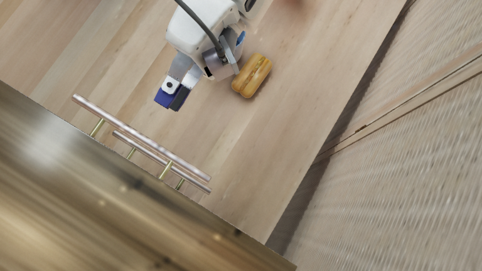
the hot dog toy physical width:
1.9 inches
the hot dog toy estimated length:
3.6 inches
